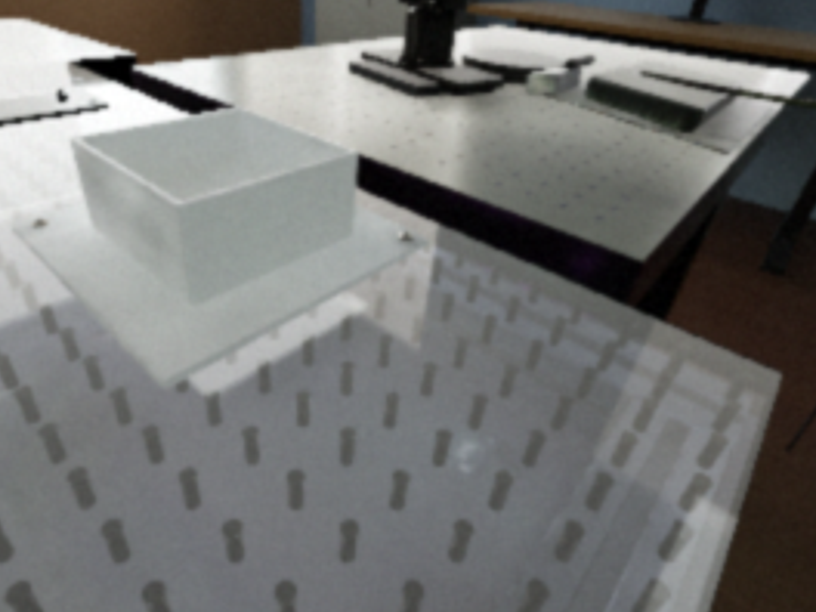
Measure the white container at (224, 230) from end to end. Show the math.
Actual size ≈ 15.6 cm
Opposite edges: (71, 290), (339, 142)
Size in pixels = sqrt((339 - 71)^2 + (290 - 142)^2) = 306 px
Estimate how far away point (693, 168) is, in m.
0.423
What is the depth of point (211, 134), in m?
0.323
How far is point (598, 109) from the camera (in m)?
0.557
